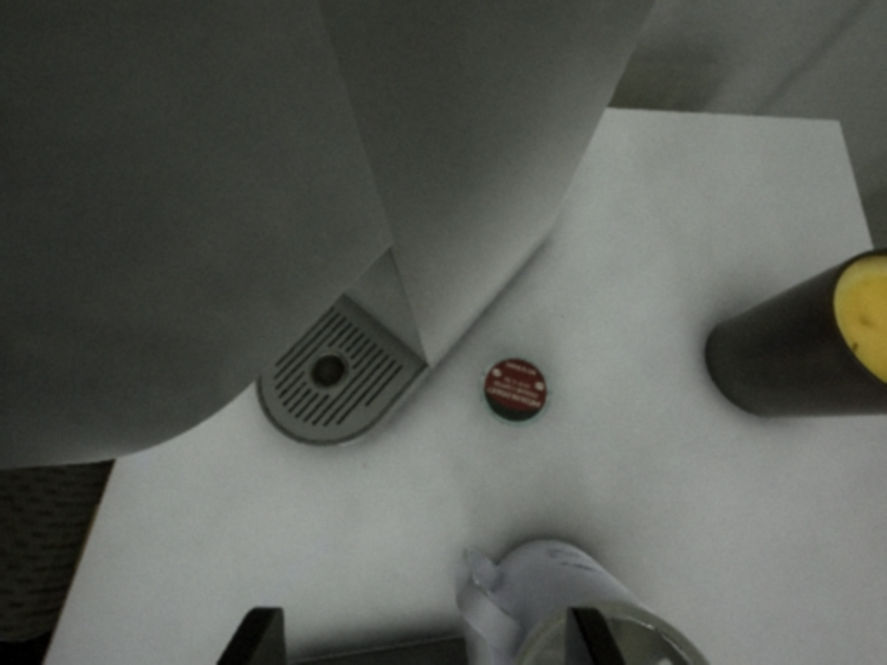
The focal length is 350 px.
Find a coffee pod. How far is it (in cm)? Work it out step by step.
Location: (513, 404)
Edges: (488, 363), (542, 417)
Size in pixels = sqrt((542 - 488)**2 + (417 - 363)**2) = 76 px
True size ~ 4.8 cm
Distance = focal length * true size / size in pixels = 350 * 4.8 / 76 = 22.1 cm
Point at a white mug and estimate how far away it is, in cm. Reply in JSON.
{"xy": [541, 594], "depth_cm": 17.1}
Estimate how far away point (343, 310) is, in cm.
27.0
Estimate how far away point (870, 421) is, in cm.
26.2
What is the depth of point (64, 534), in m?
0.319
